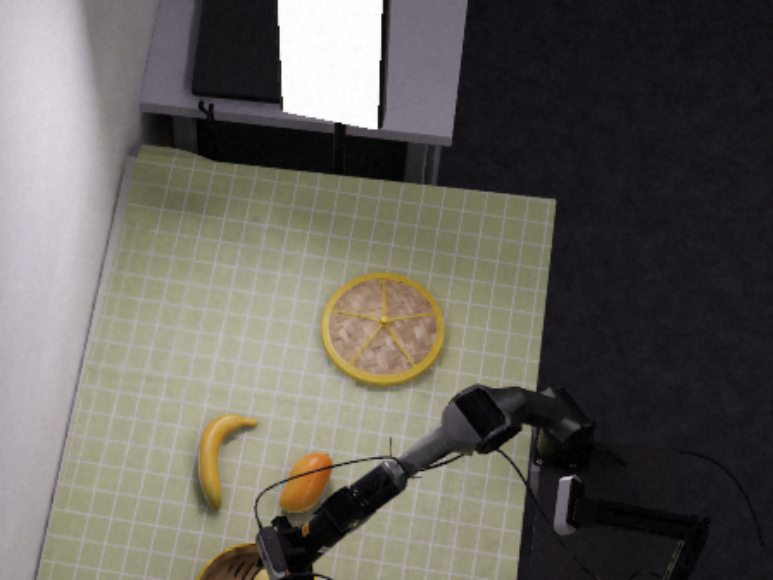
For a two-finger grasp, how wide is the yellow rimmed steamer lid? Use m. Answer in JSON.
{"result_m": 0.22}

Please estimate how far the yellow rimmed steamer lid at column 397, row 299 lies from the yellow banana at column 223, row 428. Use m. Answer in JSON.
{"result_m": 0.40}

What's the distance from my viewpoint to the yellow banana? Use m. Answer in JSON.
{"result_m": 3.72}

